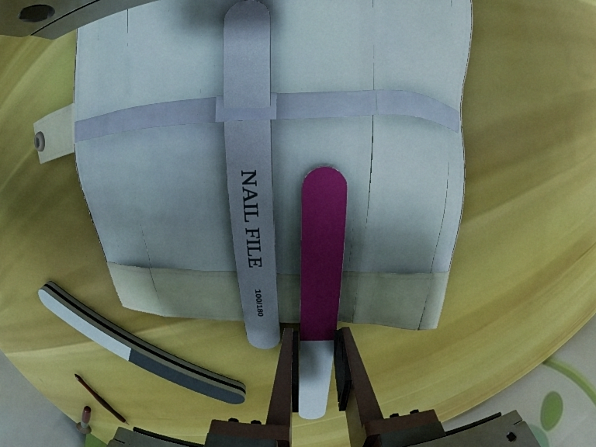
Which is nearest the camera out of the light grey nail file at pixel (243, 155) and the red handled powder brush at pixel (87, 414)? The light grey nail file sits closer.
camera-to-pixel (146, 401) minus camera-to-pixel (533, 186)? About 6.4 centimetres further away.
Say the depth of pixel (120, 249). 12.1 centimetres.
Pixel (292, 53) — depth? Around 9.3 centimetres.
What's the as-the-crow-flies distance from the red handled powder brush at pixel (87, 414) to pixel (533, 186)? It comes to 52.7 centimetres.
What is the distance between the camera and pixel (371, 42)? 9.0 centimetres.
Compare the depth of pixel (511, 222) and pixel (290, 363). Which is farther? Looks like pixel (511, 222).
